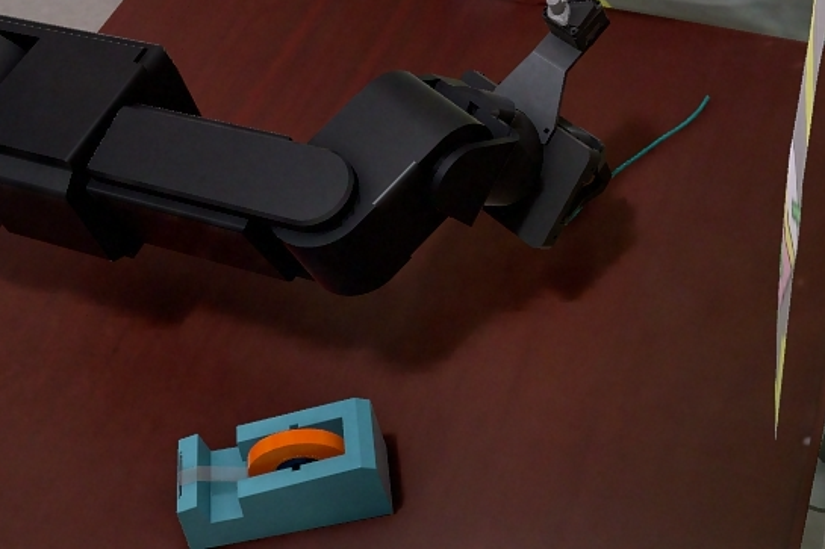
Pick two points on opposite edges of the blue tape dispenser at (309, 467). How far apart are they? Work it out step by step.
Real size: about 11.2 cm
Endpoints: (177, 491), (387, 453)
Apparent size = sqrt((387 - 177)^2 + (491 - 453)^2) = 213 px
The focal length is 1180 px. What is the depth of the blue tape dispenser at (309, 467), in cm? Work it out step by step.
Distance from the camera = focal length * real size / apparent size = 1180 * 11.2 / 213 = 62.0 cm
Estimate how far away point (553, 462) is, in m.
0.676
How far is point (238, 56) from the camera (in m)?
0.913
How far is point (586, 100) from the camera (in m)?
0.857
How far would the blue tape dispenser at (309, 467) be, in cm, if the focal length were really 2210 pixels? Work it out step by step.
Distance from the camera = focal length * real size / apparent size = 2210 * 11.2 / 213 = 116.2 cm
